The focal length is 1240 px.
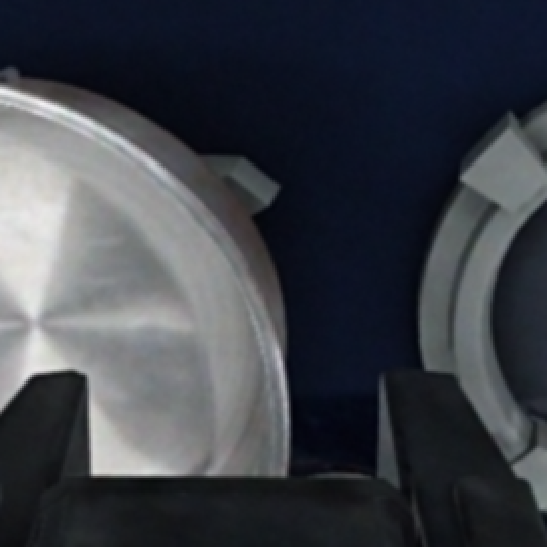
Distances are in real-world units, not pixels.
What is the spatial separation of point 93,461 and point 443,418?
0.088 metres

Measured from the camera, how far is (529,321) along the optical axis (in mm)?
208

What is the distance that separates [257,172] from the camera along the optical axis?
208 mm

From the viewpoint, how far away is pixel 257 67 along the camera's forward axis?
20.3 cm

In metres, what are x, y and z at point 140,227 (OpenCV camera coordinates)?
(-0.022, -0.008, 0.204)

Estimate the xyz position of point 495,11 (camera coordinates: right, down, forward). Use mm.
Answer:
(35, -41, 193)

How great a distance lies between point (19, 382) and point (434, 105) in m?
0.087

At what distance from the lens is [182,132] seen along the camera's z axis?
0.209 metres

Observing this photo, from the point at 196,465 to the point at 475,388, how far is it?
0.050 metres

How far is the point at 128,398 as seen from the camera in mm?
216

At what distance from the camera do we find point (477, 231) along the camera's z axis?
0.199m

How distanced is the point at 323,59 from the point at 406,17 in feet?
0.049

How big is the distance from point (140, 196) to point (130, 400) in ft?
0.123

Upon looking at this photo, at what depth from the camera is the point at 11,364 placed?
8.58 inches

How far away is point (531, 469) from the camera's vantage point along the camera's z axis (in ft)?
0.684

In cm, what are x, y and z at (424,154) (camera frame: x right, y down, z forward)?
(2.5, -2.0, 20.3)

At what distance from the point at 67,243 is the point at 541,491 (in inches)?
3.54

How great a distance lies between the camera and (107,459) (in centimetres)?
22.1
